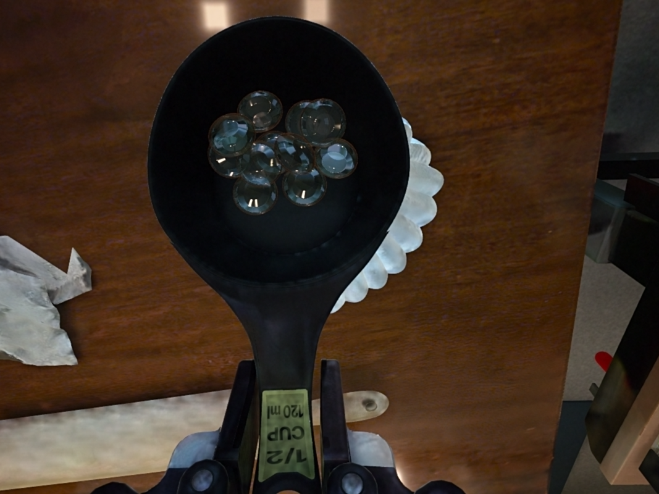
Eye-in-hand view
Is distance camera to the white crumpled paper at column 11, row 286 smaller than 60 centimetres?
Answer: Yes.
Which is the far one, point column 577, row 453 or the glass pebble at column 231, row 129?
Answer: point column 577, row 453
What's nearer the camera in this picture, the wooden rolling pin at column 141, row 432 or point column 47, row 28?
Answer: point column 47, row 28
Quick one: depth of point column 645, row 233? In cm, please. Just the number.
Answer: 47
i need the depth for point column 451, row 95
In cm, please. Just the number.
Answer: 24
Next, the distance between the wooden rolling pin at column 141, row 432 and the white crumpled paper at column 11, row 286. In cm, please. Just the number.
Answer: 15
